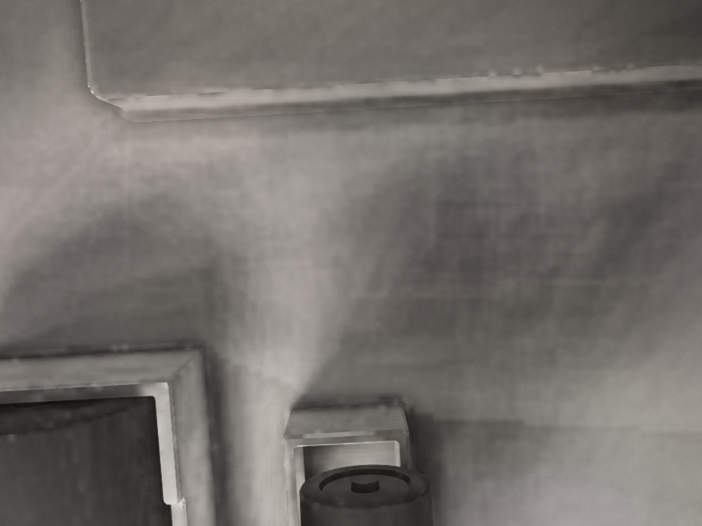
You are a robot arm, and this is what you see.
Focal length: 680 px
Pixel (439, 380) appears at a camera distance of 11 centimetres.
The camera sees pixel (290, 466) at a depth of 10 centimetres.
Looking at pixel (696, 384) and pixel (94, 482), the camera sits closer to pixel (94, 482).
